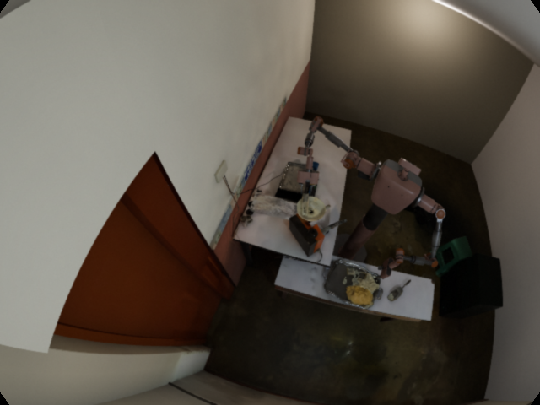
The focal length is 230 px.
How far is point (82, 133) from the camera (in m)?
0.40
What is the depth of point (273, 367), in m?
1.92
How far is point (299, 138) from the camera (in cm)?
242.7
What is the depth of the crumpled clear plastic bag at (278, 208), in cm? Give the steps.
Actual size ≈ 36.4 cm
Opposite edges: (253, 201), (294, 213)
Apparent size = √((294 - 253)² + (213 - 201)²) = 43 px
Depth = focal length × actual size / apparent size = 230 × 36.4 / 43 = 194.7 cm
